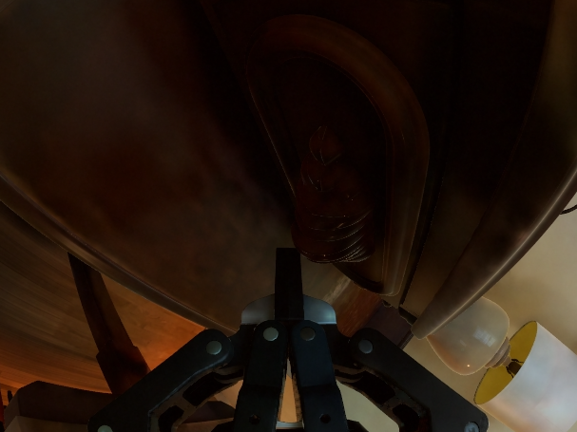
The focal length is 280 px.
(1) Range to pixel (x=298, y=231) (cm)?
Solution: 11.4 centimeters
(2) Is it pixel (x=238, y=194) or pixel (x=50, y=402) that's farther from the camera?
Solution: pixel (x=50, y=402)
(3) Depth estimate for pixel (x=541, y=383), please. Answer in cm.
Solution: 40.2 centimeters
